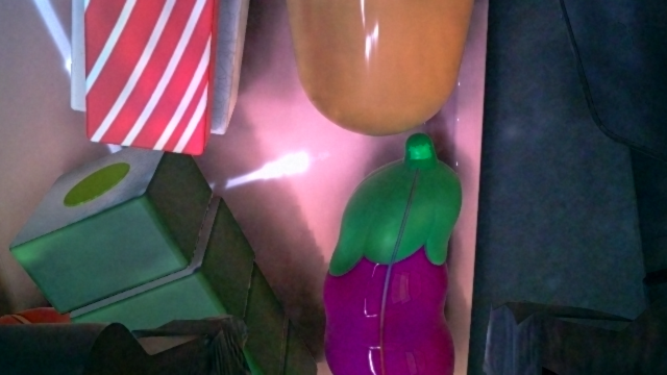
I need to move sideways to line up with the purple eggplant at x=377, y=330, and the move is 0.4 centimeters to the right.
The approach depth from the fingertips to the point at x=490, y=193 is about 5.7 centimeters.
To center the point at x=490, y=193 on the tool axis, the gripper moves 3.7 centimeters to the right and 2.4 centimeters up.
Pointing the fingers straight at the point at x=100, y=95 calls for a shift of 5.6 centimeters to the left and 5.0 centimeters up.
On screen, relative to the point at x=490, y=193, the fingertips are lower.
